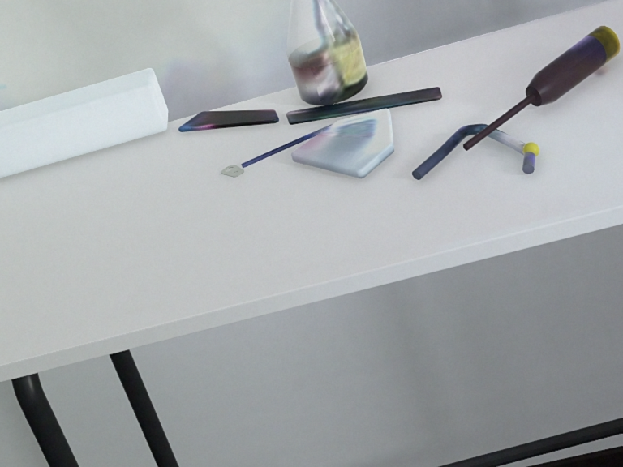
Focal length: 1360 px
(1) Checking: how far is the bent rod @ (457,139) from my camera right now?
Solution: 114 centimeters
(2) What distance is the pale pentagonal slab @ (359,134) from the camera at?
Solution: 120 centimeters
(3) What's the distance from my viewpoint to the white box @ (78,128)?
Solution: 133 centimeters
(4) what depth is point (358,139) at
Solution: 119 centimeters
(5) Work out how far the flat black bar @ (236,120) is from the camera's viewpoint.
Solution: 131 centimeters
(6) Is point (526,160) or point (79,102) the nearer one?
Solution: Point (526,160)
